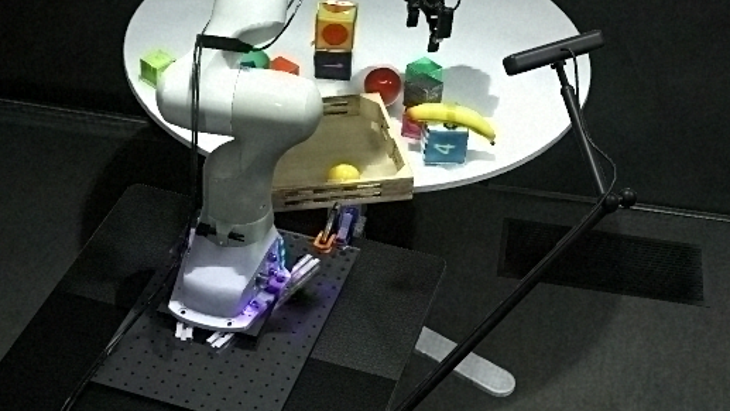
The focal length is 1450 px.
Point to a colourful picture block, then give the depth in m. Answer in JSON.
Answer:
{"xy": [342, 26], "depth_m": 2.934}

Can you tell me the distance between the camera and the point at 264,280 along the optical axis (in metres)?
2.305

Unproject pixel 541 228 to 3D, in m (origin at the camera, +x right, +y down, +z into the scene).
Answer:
(0.464, 0.059, 3.864)

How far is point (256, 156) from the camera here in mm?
2194

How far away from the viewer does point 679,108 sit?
3728 mm

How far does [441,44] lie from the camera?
3166 mm

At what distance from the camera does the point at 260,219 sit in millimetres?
2295

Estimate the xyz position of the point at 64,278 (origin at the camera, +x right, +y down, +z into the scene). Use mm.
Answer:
(-505, 123, 2422)

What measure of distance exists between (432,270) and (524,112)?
0.608 metres

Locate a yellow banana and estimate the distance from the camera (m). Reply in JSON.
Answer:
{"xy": [475, 122], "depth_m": 2.769}

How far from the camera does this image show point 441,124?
109.68 inches

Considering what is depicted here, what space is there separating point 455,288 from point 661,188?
2.150ft

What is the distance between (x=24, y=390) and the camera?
2.214 meters

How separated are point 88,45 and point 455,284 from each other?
1203mm

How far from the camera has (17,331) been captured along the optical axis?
3.428m

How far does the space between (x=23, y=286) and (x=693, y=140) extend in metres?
1.741
